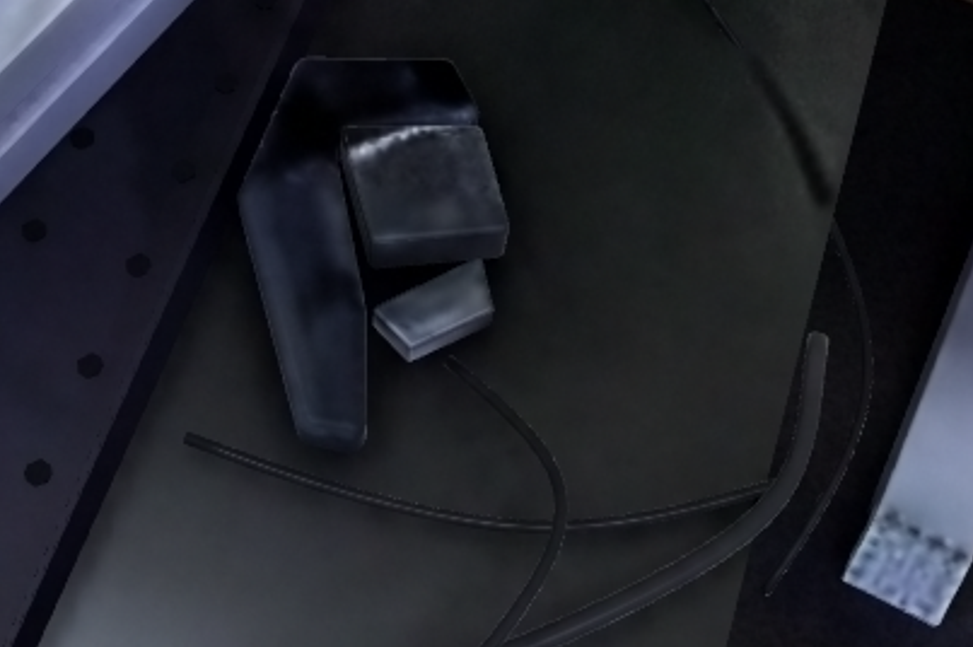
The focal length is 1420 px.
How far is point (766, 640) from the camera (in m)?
1.03
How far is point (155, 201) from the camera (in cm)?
32.7
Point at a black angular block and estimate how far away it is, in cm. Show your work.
Position in the image: (310, 305)
Edges: (256, 273), (504, 209)
Apparent span = sqrt((504 - 256)**2 + (273 - 209)**2) = 256 px
Real span ~ 5.9 cm
Distance from the camera = focal length * real span / apparent span = 1420 * 5.9 / 256 = 32.7 cm
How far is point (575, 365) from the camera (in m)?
0.34
